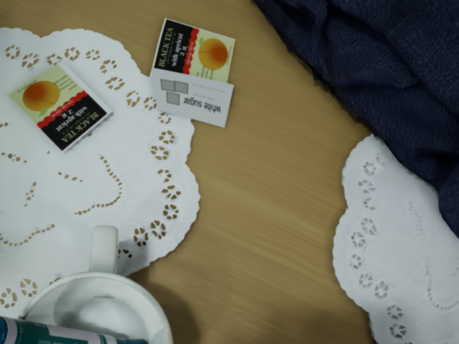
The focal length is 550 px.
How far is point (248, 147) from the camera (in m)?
0.47
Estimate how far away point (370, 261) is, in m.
0.45
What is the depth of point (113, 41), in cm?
46.8
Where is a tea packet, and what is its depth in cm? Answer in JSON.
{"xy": [61, 107], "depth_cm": 44.1}
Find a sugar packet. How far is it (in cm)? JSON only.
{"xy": [181, 92], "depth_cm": 46.0}
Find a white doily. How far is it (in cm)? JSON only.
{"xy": [51, 193], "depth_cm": 42.8}
